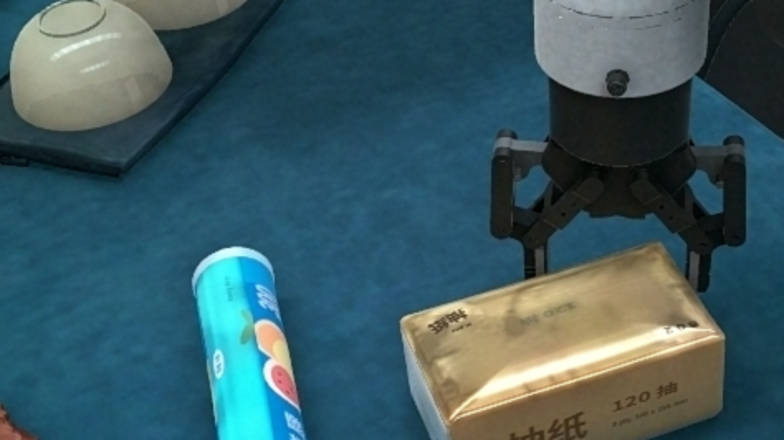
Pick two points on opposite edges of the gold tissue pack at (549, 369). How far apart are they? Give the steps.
True size ~ 16.7 cm
Opposite edges: (420, 412), (710, 317)
Apparent size = sqrt((710 - 420)**2 + (412 - 317)**2) = 305 px
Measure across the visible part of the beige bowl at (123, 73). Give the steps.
True size ~ 11.4 cm
Opposite edges: (9, 63), (171, 63)
Apparent size = 171 - 9 = 162 px
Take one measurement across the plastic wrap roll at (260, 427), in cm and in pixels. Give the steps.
True size ~ 4.7 cm
Opposite edges: (217, 436), (302, 419)
Apparent size = sqrt((302 - 217)**2 + (436 - 419)**2) = 87 px
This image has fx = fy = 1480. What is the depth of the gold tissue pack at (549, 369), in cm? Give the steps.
Depth = focal length * true size / apparent size = 1480 * 16.7 / 305 = 81.0 cm
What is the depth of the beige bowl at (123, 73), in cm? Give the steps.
Depth = focal length * true size / apparent size = 1480 * 11.4 / 162 = 104.1 cm
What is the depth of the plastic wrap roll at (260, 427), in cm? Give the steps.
Depth = focal length * true size / apparent size = 1480 * 4.7 / 87 = 80.0 cm
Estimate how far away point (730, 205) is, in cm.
80.8
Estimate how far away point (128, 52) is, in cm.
107.3
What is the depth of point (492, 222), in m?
0.830
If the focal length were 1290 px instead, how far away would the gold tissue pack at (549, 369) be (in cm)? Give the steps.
Depth = focal length * true size / apparent size = 1290 * 16.7 / 305 = 70.6 cm
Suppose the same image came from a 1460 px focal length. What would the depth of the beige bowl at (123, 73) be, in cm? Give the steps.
Depth = focal length * true size / apparent size = 1460 * 11.4 / 162 = 102.7 cm
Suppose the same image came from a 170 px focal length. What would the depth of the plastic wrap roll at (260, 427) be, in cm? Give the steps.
Depth = focal length * true size / apparent size = 170 * 4.7 / 87 = 9.2 cm
